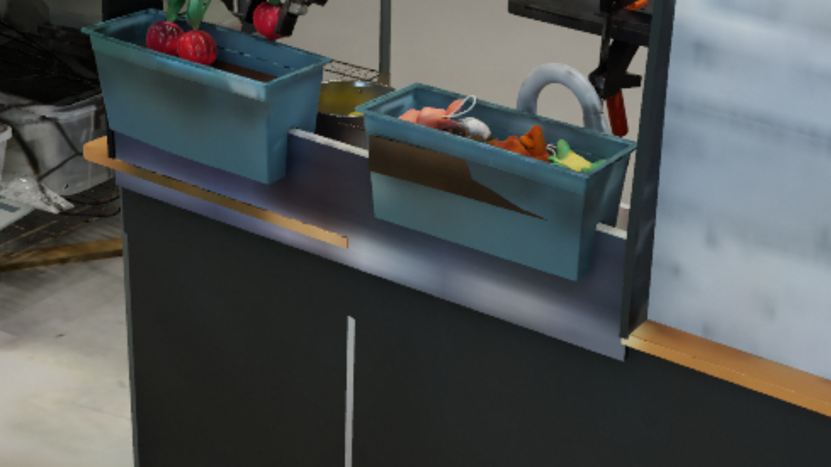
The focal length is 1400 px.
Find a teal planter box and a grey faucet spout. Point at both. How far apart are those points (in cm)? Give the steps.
Teal planter box: at (237, 106), depth: about 143.4 cm
Grey faucet spout: at (570, 80), depth: about 135.3 cm
Offset in the image plane: about 34.6 cm
Depth offset = 143.4 - 135.3 = 8.1 cm
Straight-line distance = sqrt(offset in the image plane^2 + depth offset^2) = sqrt(34.6^2 + 8.1^2) = 35.5 cm
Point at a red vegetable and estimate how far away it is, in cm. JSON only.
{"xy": [274, 7], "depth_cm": 149.9}
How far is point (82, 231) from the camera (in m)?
2.652
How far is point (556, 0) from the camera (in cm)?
182.4
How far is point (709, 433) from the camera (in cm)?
132.3
